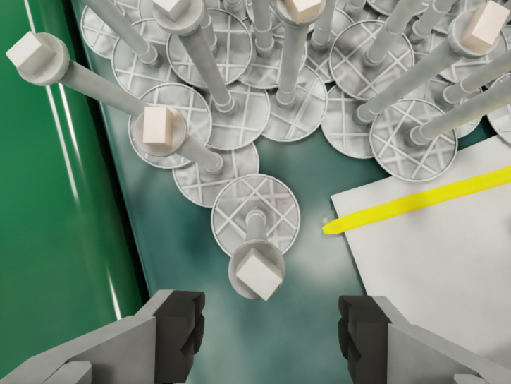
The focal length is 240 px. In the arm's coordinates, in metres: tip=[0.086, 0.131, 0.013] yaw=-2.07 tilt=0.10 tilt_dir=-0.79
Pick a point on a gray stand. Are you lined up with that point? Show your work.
Gray stand: at (251, 241)
Spot straight below the gripper: (270, 285)
Offset right in the image ≈ -0.010 m
Offset up in the image ≈ 0.018 m
Image right, in the arm's axes = (cos(yaw), sin(yaw)) = (cos(-2.07), sin(-2.07)) = (-0.479, -0.878)
Image up, in the arm's axes = (-sin(yaw), cos(yaw)) = (0.878, -0.479)
Move = offset right × image right + offset up × image up = -0.010 × (-0.479, -0.878) + 0.018 × (0.878, -0.479) = (0.021, 0.000) m
New position = tip + move = (0.086, 0.131) + (0.021, 0.000) = (0.107, 0.131) m
Distance to move = √(0.021² + 0.000²) = 0.021 m
Lined up (within 0.02 m)? 0.021 ≥ 0.02, so no
